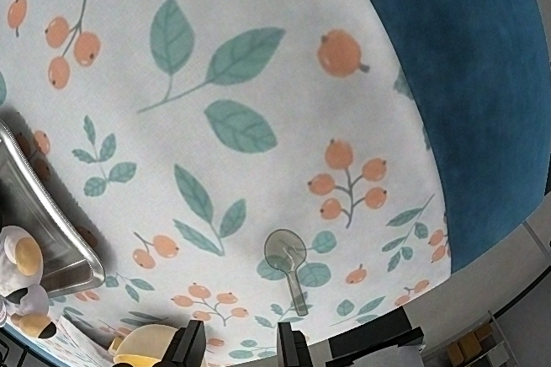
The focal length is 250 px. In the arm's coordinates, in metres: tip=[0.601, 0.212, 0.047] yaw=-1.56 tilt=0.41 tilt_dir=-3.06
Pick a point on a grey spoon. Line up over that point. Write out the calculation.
Grey spoon: pixel (283, 253)
Spot straight below the gripper: (241, 246)
Offset right in the image ≈ 0.033 m
Offset up in the image ≈ -0.007 m
Image right, in the arm's axes = (cos(yaw), sin(yaw)) = (cos(-1.56), sin(-1.56)) = (0.011, -1.000)
Image up, in the arm's axes = (-sin(yaw), cos(yaw)) = (1.000, 0.011)
Move = offset right · image right + offset up · image up = 0.033 · (0.011, -1.000) + (-0.007) · (1.000, 0.011) = (-0.007, -0.033) m
New position = tip + move = (0.601, 0.212) + (-0.007, -0.033) = (0.594, 0.179) m
Length of the move = √((-0.007)² + (-0.033)²) = 0.034 m
Lined up before the move (within 0.02 m)? 0.034 ≥ 0.02, so no
